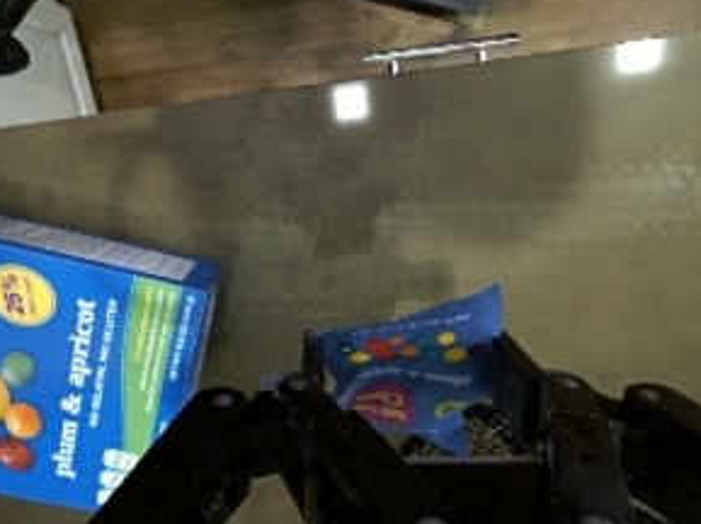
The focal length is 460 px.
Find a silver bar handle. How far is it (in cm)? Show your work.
Position in the image: (408, 54)
Edge pixels: (363, 64), (519, 44)
Size in pixels = sqrt((519 - 363)**2 + (64 - 44)**2) = 157 px
Actual size ~ 13.2 cm
Depth = focal length * actual size / size in pixels = 460 * 13.2 / 157 = 38.7 cm
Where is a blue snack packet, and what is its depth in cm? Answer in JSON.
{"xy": [406, 391], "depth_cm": 16.6}
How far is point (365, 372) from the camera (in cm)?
16.4
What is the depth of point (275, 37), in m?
1.09
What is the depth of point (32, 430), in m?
0.28
